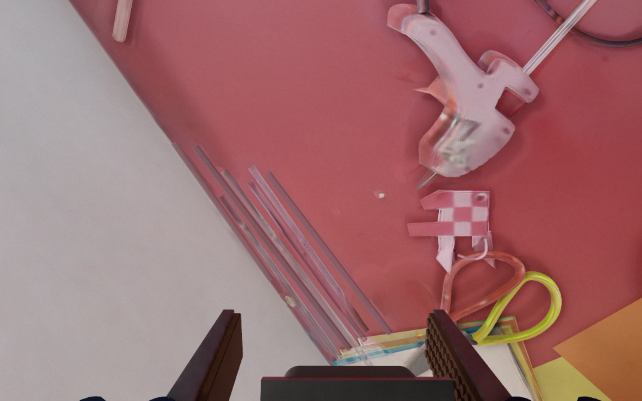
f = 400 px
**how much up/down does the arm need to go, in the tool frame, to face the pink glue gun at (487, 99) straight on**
Up 9.8 centimeters

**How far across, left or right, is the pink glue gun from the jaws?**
Right 12.8 centimeters

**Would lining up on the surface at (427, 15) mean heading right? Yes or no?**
Yes

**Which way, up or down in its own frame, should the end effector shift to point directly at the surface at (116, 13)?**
Up

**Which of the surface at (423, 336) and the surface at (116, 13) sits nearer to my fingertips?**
The surface at (423, 336)

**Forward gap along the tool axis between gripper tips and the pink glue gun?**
About 16.9 centimeters

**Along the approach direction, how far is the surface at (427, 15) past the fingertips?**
About 17.7 centimeters

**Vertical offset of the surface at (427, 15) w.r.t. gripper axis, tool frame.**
Up 16.2 centimeters

